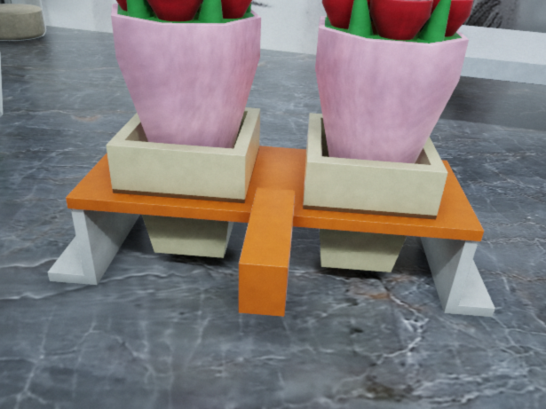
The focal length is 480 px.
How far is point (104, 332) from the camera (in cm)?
17.9
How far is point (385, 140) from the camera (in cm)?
17.0
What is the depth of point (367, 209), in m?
0.18
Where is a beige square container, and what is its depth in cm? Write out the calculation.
Pixel: (227, 172)
Endpoints: (107, 155), (257, 155)
Apparent size = 257 - 107 = 150 px
Real size ≈ 5.7 cm
Depth = focal length · real size / apparent size = 480 · 5.7 / 150 = 18.2 cm
